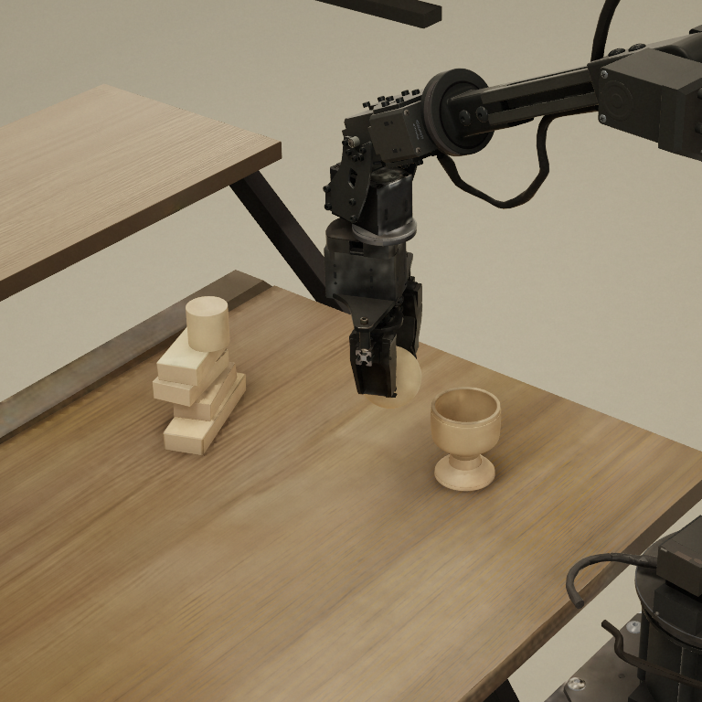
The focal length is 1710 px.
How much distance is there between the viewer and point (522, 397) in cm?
125.7

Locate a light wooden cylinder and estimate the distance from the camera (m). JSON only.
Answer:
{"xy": [211, 321], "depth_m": 1.196}

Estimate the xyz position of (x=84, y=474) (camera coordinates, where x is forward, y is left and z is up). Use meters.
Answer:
(1.183, 0.184, -0.086)

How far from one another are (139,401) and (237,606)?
0.253 m

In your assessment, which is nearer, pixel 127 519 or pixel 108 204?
pixel 127 519

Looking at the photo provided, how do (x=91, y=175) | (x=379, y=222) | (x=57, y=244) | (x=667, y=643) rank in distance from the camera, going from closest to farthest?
(x=667, y=643)
(x=379, y=222)
(x=57, y=244)
(x=91, y=175)

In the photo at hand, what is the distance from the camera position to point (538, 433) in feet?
3.987

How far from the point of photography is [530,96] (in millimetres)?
911

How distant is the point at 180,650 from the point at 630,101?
1.448 feet

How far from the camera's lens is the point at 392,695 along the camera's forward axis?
0.986 metres

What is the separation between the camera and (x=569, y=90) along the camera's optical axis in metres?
0.888

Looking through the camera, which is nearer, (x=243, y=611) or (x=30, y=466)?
(x=243, y=611)

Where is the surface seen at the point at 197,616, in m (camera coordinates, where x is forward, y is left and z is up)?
(1.050, 0.094, -0.163)

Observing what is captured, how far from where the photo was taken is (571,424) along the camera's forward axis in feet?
4.017

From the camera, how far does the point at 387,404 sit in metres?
1.107

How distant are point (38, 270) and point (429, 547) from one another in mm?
329

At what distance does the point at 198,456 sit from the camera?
1199 millimetres

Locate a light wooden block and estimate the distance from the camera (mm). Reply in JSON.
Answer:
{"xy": [160, 391], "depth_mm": 1206}

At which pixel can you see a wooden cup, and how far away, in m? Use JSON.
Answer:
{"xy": [473, 425], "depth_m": 1.126}

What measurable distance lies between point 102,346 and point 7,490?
19.4 centimetres
